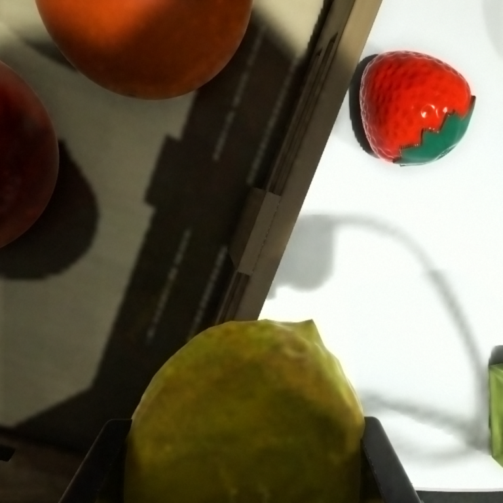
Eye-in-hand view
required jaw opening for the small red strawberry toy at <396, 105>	0.05 m
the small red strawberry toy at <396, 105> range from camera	0.18 m
